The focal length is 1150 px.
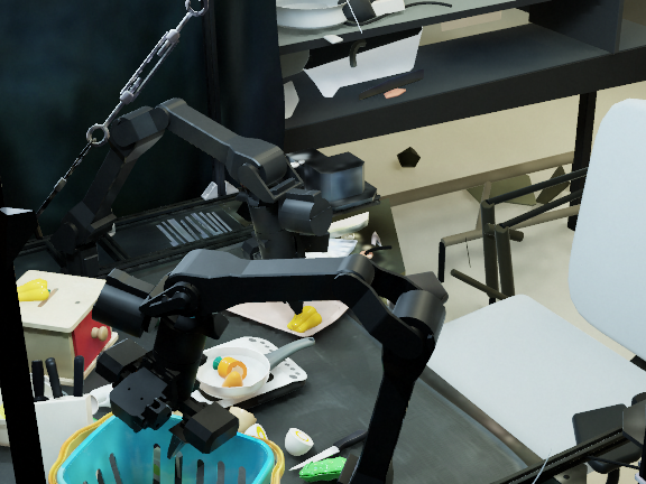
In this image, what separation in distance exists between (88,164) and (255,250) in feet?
1.850

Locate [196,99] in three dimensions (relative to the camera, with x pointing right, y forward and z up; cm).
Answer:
(-25.0, 228.4, 28.3)

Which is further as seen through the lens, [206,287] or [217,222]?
[217,222]

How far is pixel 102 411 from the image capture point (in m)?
1.735

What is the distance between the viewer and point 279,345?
6.198 feet

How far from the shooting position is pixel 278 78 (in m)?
2.459

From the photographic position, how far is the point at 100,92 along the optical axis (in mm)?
2188

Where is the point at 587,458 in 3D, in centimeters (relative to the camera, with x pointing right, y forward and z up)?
(37.1, 160.4, -30.5)

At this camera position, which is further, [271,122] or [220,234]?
[271,122]

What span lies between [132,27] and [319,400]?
2.708ft

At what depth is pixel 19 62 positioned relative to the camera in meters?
2.158

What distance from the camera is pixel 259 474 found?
54.96 inches

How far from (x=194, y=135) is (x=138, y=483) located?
0.541 metres

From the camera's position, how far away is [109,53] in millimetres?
2160

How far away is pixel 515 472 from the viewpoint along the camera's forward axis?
1592 millimetres

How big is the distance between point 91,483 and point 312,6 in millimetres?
1670

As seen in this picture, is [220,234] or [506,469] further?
[220,234]
